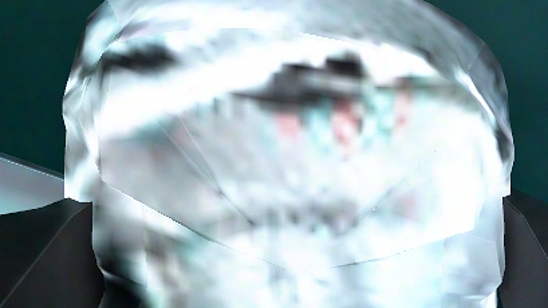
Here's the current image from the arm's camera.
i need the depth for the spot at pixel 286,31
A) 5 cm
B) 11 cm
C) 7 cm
B

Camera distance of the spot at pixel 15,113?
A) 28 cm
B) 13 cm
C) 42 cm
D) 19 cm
D

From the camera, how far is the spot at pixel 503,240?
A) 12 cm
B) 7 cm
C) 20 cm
A

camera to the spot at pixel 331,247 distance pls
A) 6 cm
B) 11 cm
B

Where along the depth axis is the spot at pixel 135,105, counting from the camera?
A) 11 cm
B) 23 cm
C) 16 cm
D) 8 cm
A

